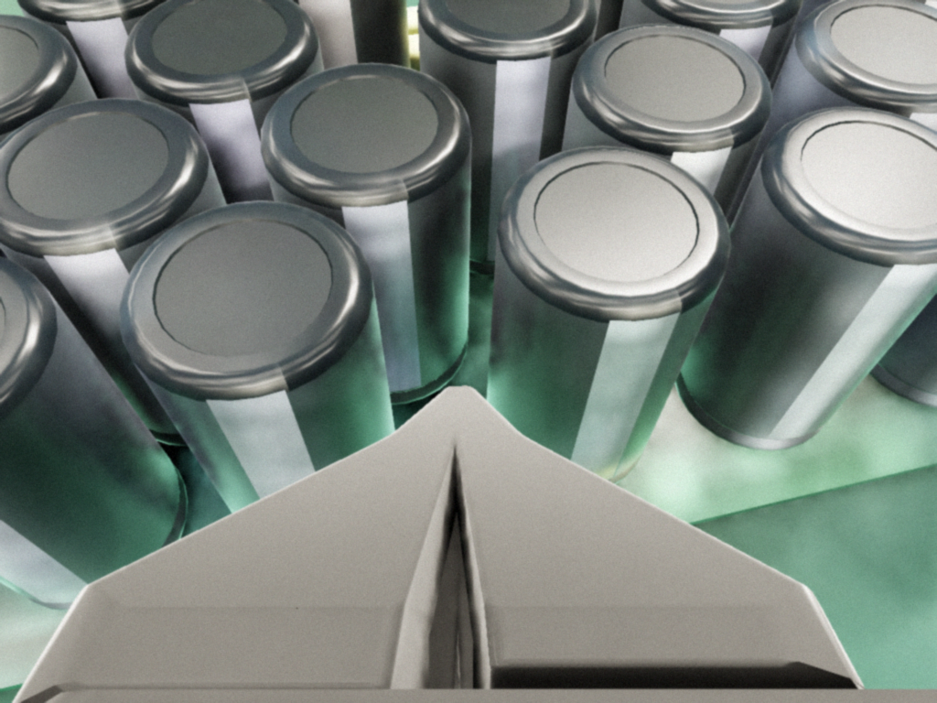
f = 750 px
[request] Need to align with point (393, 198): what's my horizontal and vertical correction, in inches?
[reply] Go 0.4in left and 1.2in up.
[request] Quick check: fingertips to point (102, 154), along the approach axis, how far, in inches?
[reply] Approx. 0.9in.
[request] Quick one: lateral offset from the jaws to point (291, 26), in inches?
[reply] 1.2in left or so.
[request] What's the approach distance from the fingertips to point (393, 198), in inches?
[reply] Approximately 0.6in.
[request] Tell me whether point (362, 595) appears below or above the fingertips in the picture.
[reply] Point (362, 595) appears below the fingertips in the picture.
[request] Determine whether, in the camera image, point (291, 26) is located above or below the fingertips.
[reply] In the camera image, point (291, 26) is above the fingertips.
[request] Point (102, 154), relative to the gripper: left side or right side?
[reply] Hmm, left.
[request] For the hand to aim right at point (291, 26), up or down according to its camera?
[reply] The answer is up.
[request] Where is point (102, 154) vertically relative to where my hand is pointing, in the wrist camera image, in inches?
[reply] Nudge it 1.4in up.
